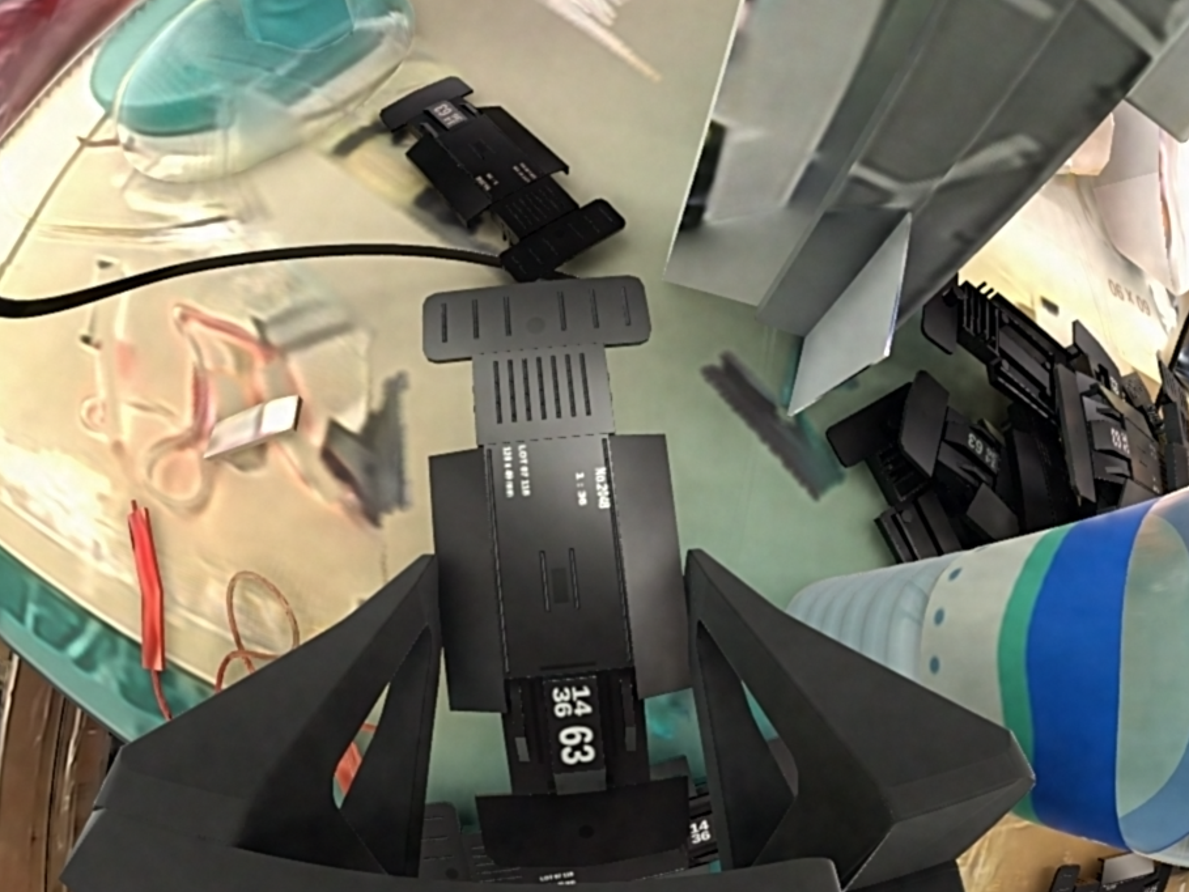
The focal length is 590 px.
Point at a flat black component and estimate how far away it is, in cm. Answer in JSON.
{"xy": [602, 615], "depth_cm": 10.8}
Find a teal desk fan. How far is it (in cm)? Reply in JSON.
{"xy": [283, 45], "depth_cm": 22.4}
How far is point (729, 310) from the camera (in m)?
0.220
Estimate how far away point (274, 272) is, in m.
0.220
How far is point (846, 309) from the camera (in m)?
0.174
